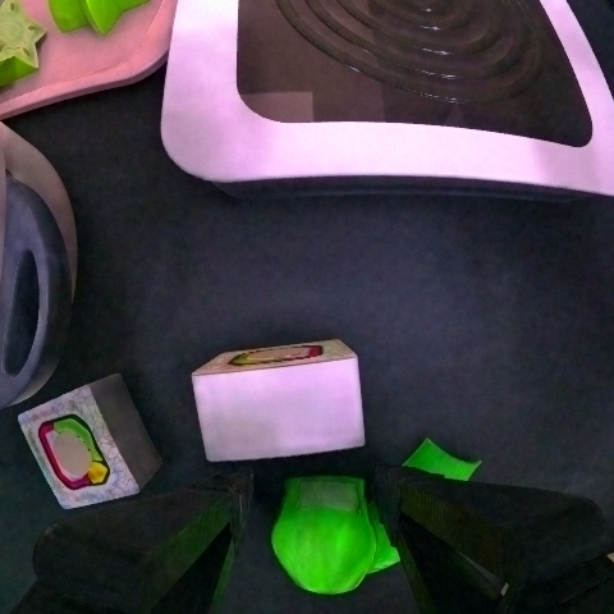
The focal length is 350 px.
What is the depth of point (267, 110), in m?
0.076
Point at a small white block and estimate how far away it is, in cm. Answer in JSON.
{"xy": [283, 417], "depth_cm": 7.4}
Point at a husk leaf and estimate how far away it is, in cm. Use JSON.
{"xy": [337, 548], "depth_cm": 10.9}
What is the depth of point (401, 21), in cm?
7.6
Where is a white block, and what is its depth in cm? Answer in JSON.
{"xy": [73, 457], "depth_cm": 9.0}
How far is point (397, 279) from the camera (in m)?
0.111
